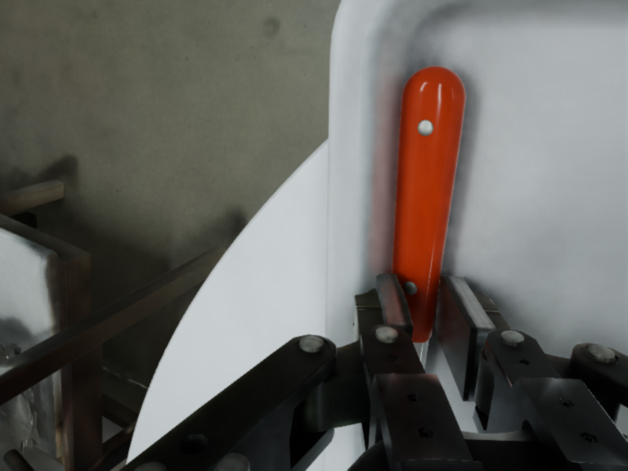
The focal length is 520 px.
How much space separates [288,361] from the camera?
11.4cm

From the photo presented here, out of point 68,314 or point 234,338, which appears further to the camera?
point 68,314

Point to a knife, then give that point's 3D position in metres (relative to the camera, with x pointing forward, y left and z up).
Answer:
(421,108), at (0.147, -0.030, 0.036)

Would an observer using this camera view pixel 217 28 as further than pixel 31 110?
No

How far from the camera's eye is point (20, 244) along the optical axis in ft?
2.668

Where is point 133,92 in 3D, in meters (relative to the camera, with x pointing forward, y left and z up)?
(1.142, 0.393, 0.311)

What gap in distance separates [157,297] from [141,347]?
0.479 metres

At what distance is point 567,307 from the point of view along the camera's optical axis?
157 millimetres

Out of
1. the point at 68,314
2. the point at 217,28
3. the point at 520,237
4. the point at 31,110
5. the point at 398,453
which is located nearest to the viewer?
the point at 398,453

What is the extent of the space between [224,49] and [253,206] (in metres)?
0.312

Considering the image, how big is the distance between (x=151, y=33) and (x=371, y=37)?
1.068 metres

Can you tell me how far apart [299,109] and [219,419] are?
92.2 cm

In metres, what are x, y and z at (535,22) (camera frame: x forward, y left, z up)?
(0.139, -0.059, 0.057)

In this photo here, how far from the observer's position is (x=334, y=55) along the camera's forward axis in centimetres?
13.9

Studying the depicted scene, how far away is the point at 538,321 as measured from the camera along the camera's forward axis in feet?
0.530

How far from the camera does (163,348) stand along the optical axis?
134.0 cm

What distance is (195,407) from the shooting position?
25.2 centimetres

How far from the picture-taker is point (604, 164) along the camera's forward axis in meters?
0.142
